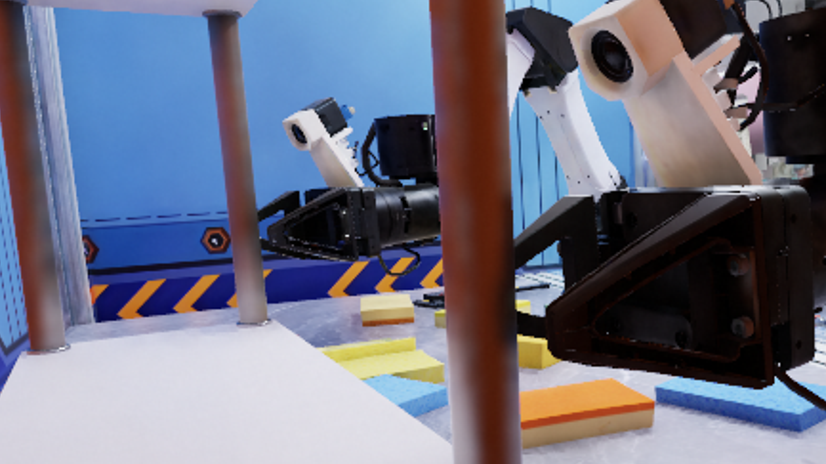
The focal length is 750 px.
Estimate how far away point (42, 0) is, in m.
0.568
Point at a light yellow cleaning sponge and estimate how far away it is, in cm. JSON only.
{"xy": [401, 304], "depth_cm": 99.7}
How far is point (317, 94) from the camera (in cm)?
125.6
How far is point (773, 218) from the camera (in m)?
0.245
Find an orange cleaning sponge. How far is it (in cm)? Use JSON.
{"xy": [615, 413], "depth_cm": 53.0}
